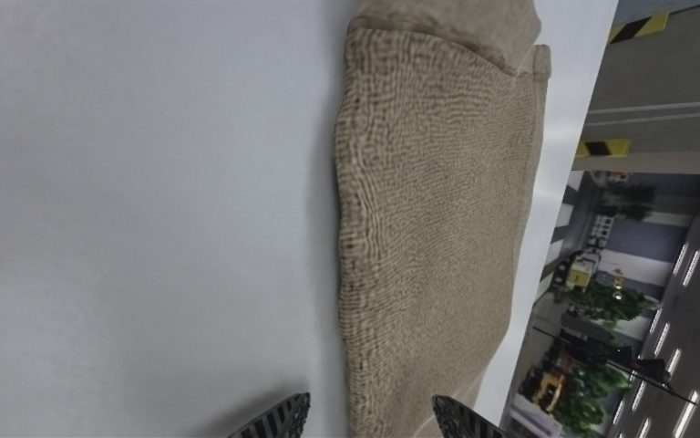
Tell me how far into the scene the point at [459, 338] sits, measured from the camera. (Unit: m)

About 0.135 meters

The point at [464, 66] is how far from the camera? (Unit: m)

About 0.076 meters

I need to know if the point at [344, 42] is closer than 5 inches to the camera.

Yep

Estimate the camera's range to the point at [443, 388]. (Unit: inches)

About 5.1 inches

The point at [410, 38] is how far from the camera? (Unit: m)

About 0.063 meters

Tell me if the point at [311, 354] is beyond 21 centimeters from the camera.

Nope

